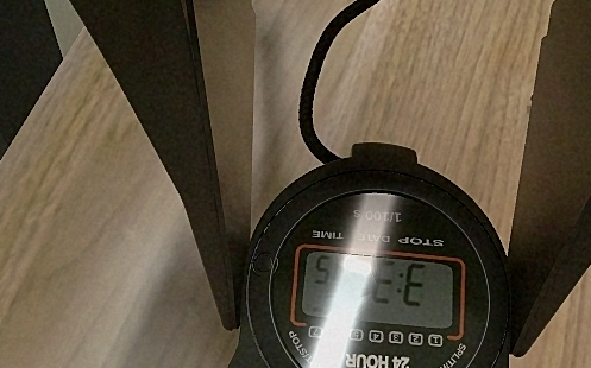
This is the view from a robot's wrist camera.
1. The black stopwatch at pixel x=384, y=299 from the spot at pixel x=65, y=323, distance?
About 13.9 cm.
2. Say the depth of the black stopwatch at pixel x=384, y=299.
About 13.0 cm.
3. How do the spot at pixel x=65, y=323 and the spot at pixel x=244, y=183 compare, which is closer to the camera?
The spot at pixel x=244, y=183.
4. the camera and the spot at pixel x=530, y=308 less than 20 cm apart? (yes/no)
Yes.
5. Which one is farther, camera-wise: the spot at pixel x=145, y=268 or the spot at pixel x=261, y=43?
The spot at pixel x=261, y=43.
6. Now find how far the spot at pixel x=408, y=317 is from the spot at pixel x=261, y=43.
About 18.1 cm.
